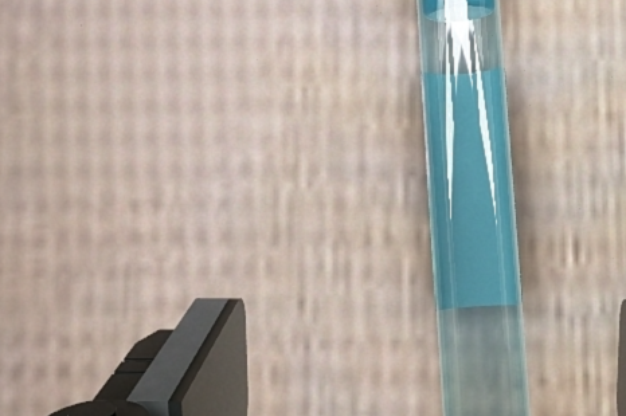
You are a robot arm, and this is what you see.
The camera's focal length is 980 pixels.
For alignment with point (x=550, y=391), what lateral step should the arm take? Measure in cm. 4.0 to the right
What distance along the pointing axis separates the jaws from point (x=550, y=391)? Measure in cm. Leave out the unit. 16.4
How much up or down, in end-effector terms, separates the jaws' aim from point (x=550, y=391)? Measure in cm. 8.4 down
